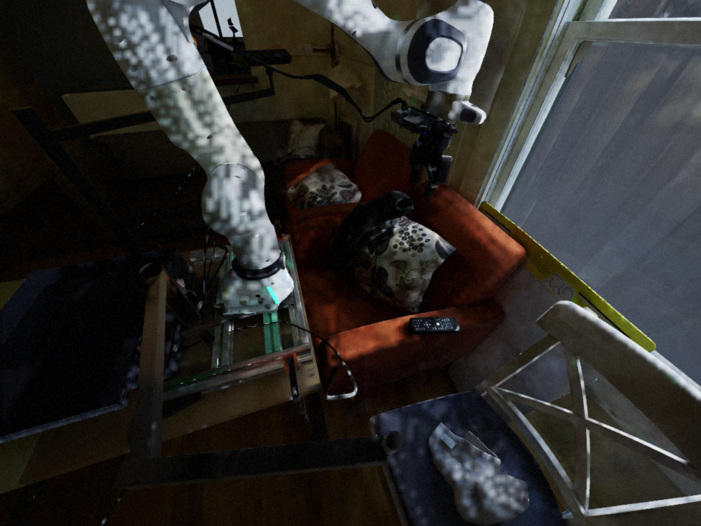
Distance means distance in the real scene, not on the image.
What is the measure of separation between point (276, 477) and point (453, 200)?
1404mm

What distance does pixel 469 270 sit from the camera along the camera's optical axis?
870mm

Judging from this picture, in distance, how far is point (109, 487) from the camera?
3.340ft

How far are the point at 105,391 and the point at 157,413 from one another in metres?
0.244

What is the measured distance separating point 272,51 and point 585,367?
1413 mm

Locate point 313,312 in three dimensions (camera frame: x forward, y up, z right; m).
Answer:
(1.075, -0.221, -0.166)

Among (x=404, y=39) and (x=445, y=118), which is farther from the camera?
(x=445, y=118)

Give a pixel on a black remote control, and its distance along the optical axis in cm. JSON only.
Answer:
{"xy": [450, 322], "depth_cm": 80.5}

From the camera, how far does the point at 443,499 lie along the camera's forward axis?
2.110ft

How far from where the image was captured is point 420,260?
88.4 cm

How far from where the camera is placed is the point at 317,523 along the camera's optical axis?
0.938m

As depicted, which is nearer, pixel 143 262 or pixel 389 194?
pixel 143 262

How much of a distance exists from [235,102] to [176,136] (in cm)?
59.5

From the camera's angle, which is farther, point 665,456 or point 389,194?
point 389,194

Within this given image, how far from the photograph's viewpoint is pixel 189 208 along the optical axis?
1.874 m

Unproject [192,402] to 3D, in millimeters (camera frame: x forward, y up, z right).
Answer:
(551, -318, -360)

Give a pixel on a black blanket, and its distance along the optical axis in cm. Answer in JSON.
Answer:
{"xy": [339, 249], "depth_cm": 109.0}

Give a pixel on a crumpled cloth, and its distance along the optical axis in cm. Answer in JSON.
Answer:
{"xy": [469, 474], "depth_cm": 60.7}

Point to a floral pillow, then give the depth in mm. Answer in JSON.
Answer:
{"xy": [413, 247], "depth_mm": 918}

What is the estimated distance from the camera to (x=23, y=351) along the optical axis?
0.483 metres

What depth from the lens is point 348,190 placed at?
1.538m
